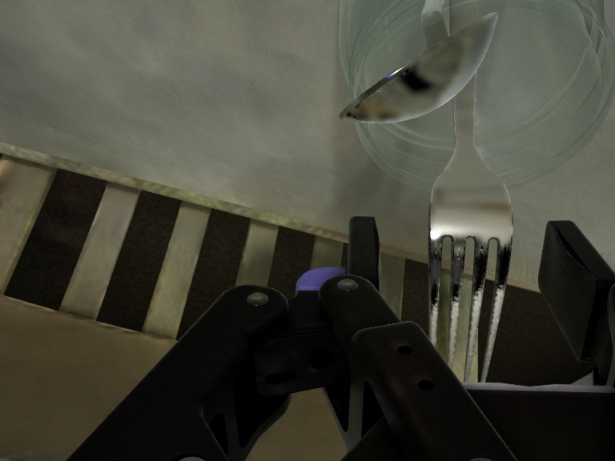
Query: how far away is the spoon at <449, 63> from the camera in this shot
Answer in centimeters.
Result: 11.3 cm, roughly.
Query: How far do you reckon the spoon at <449, 63> is from the fork at <464, 206>? Answer in centimeters.
Result: About 6.6 cm.
Query: Estimate depth: the fork at <464, 206>. Answer in centimeters.
Result: I'd say 17.2 cm.
Query: distance from the surface at <268, 455> to the surface at <299, 453>? Answer in centimeters.
Result: Roughly 2.4 cm.
Query: How far back from the lens is the surface at <359, 167>? Answer in centimeters.
Result: Estimated at 36.4 cm.
Query: So how far away from us is the surface at <359, 375> in this picture? Answer in centimeters.
Result: I'd estimate 10.3 cm.
